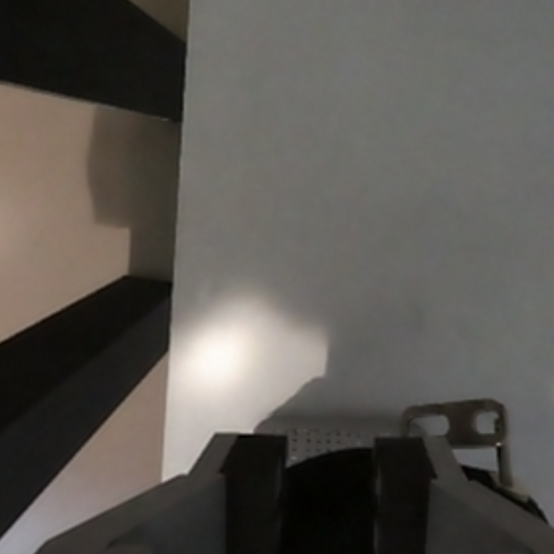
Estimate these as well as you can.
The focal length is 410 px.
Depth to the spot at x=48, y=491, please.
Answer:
127.6 cm
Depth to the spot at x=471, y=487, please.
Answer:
6.0 cm
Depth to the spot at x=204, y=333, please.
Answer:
21.2 cm
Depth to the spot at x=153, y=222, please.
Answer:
100.6 cm
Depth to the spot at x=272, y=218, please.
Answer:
19.0 cm
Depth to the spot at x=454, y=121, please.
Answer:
16.6 cm
